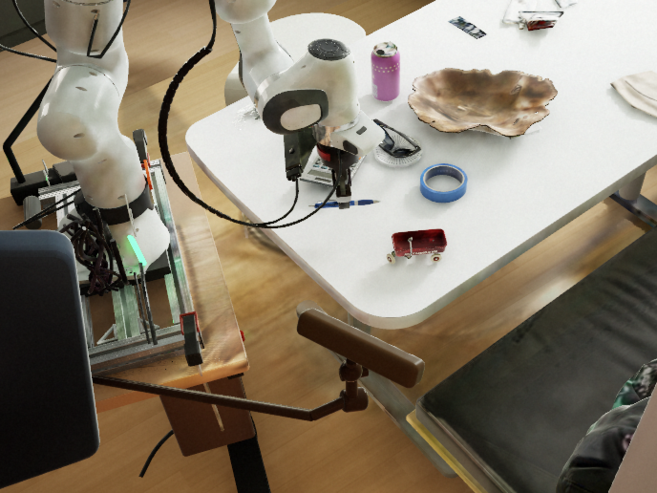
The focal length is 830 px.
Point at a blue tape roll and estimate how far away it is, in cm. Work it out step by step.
Position in the image: (463, 179)
Edge pixels: (420, 182), (466, 182)
Size in the image = 466 - 420 = 46 px
Physical size: about 9.3 cm
Distance from the camera = focal length * physical size / size in the image = 830 * 9.3 / 46 = 167.8 cm
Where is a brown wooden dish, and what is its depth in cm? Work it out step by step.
Position in the image: (510, 111)
Edge pixels: (407, 95), (545, 106)
Size in the image = sqrt((545 - 407)^2 + (106 - 95)^2) = 138 px
Physical size: about 29.3 cm
Distance from the camera = focal length * physical size / size in the image = 830 * 29.3 / 138 = 176.2 cm
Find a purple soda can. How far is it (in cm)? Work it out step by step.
Position in the image: (385, 53)
Edge pixels: (385, 42), (385, 101)
Size in the image = 101 - 42 = 59 px
Physical size: about 13.0 cm
Distance from the camera = focal length * physical size / size in the image = 830 * 13.0 / 59 = 182.9 cm
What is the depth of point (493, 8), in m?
2.114
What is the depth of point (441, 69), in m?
1.959
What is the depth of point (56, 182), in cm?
172.9
